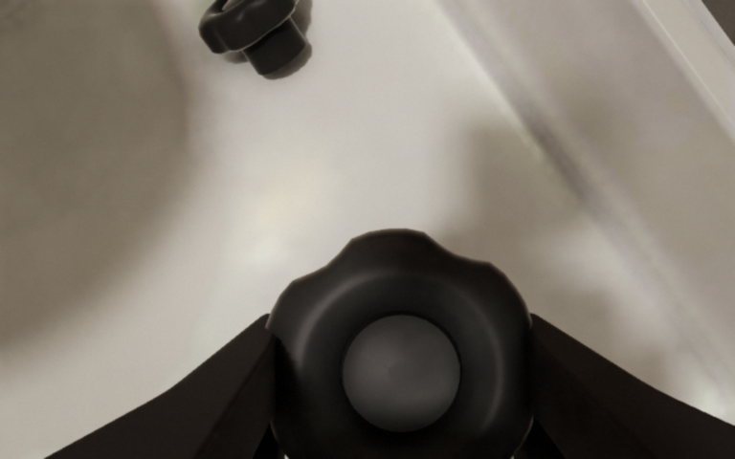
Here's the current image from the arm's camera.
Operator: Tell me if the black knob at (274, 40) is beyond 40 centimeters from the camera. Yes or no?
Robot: No
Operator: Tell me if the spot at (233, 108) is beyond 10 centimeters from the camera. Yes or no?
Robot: Yes
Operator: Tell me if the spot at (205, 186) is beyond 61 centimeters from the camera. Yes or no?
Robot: No
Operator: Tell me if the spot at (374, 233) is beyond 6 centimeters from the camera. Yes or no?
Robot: Yes
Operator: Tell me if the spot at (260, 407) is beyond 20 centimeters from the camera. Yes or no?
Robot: No
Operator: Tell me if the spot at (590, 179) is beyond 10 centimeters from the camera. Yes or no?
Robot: Yes
